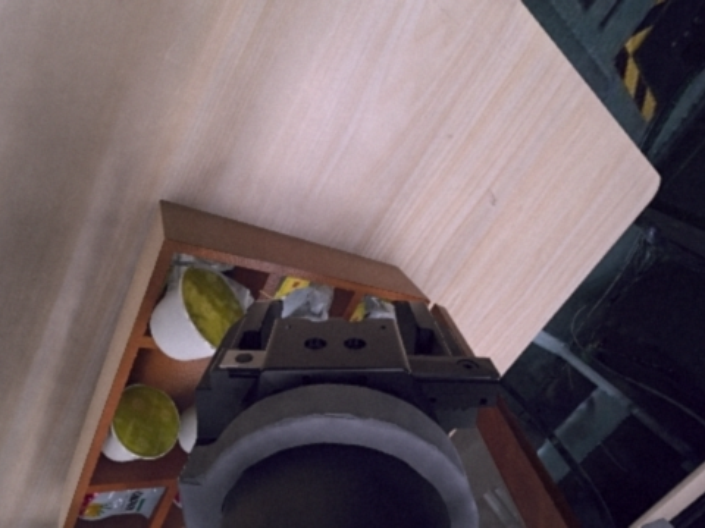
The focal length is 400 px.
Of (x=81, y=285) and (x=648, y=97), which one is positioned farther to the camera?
(x=648, y=97)

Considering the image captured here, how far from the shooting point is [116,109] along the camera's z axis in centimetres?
19.9

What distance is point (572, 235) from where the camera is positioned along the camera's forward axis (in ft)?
1.40

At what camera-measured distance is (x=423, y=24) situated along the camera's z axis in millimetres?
244

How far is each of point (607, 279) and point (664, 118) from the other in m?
0.73

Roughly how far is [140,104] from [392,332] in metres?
0.18

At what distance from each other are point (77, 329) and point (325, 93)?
0.21m

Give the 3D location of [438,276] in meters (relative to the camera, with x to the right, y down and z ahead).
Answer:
(0.078, 0.012, 0.372)

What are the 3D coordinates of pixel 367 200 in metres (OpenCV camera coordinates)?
(0.011, -0.047, 0.294)

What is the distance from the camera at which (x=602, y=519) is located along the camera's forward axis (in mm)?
824

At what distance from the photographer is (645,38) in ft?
3.83

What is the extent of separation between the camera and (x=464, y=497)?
0.273 ft

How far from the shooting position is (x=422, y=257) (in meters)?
0.35

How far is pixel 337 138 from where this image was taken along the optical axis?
0.849ft

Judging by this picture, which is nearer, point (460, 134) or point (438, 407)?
point (438, 407)

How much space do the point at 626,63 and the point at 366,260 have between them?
4.265 feet

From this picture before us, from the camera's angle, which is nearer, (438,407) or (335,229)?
(438,407)

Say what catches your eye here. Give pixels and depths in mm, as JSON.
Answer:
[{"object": "white capsule", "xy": [185, 333], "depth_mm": 193}]
